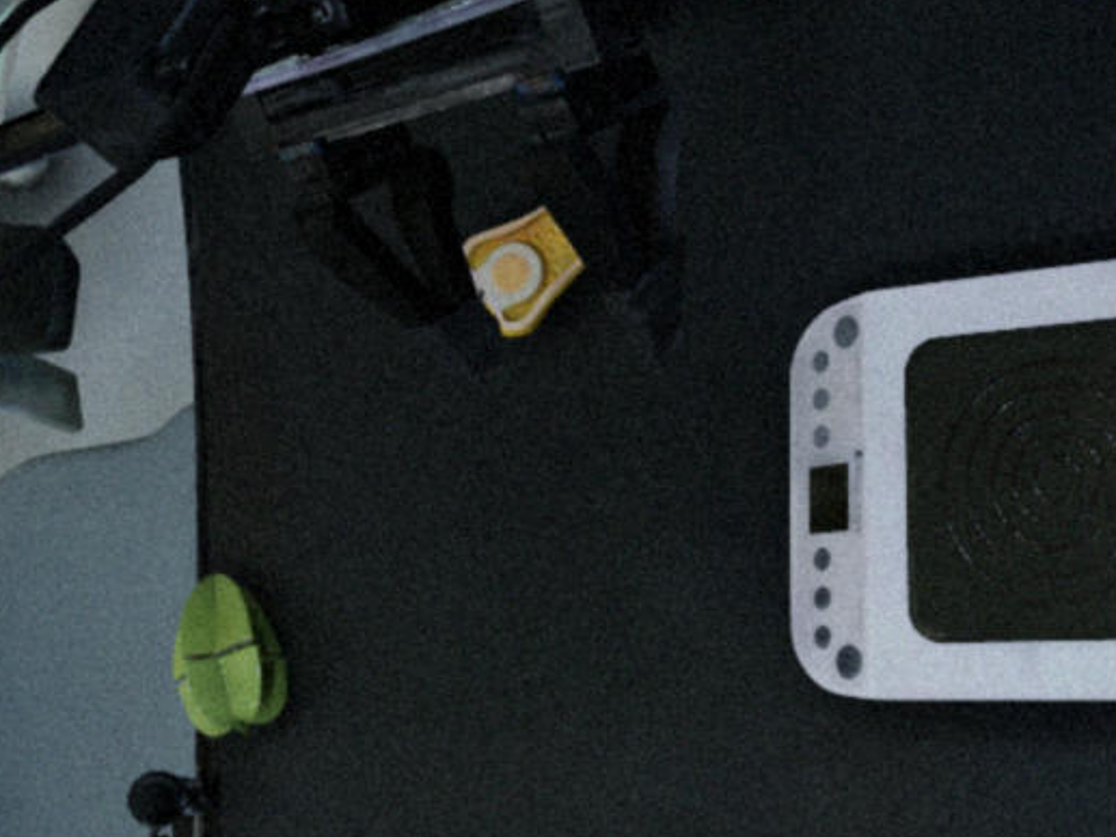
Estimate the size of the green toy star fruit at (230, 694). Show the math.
Physical size ≈ 4.8 cm
Edges: (183, 706), (286, 681)
Apparent size = √((286 - 183)² + (706 - 681)²) = 106 px
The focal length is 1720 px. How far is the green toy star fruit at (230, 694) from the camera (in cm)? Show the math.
Depth = focal length · physical size / apparent size = 1720 · 4.8 / 106 = 77.9 cm
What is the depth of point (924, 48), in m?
0.695
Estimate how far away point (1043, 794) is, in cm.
62.5
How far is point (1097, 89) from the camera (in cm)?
65.6
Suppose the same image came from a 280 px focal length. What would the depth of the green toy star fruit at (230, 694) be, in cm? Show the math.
Depth = focal length · physical size / apparent size = 280 · 4.8 / 106 = 12.7 cm
